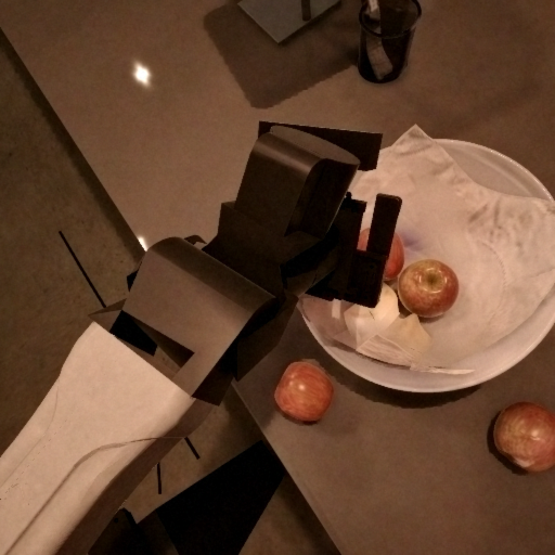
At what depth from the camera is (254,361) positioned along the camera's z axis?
0.665 ft

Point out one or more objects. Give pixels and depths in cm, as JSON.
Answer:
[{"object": "black cup", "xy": [394, 53], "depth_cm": 63.8}, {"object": "white bowl", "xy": [363, 365], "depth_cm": 47.9}, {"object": "red apple", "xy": [314, 391], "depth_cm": 49.0}]

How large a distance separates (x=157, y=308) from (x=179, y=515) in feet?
1.791

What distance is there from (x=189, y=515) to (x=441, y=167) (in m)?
0.650

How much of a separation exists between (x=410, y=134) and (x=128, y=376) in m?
0.450

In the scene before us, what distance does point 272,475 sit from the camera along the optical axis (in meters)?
1.182

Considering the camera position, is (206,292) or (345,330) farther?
(345,330)

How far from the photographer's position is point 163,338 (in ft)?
0.594

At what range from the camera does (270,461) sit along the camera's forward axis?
1.271 metres

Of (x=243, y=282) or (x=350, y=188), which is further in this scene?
(x=350, y=188)

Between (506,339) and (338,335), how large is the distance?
7.71 inches

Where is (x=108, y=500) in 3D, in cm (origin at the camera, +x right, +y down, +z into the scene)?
(-7.6, 10.0, 16.9)

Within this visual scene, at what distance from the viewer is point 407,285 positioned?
50.2 cm

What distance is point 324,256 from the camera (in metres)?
0.287

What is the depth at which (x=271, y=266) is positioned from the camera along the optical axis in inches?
8.51

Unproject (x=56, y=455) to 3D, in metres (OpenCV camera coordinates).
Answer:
(-0.092, 0.074, 0.157)

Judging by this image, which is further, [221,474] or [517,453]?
[221,474]

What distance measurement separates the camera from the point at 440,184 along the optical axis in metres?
0.512
